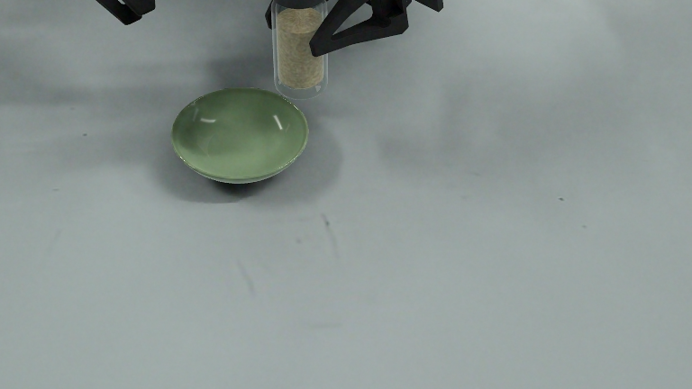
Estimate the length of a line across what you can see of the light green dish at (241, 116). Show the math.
Physical size ~ 10.0 cm
Edge pixels: (170, 135), (307, 135)
Size in pixels = 307 - 170 = 137 px
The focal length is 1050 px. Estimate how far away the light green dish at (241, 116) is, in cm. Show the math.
Distance from the camera = focal length * physical size / size in pixels = 1050 * 10.0 / 137 = 76.6 cm
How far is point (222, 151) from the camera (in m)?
0.78
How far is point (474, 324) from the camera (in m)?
0.67
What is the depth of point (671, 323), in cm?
67.9
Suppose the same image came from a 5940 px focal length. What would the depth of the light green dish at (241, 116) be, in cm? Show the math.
Distance from the camera = focal length * physical size / size in pixels = 5940 * 10.0 / 137 = 433.6 cm
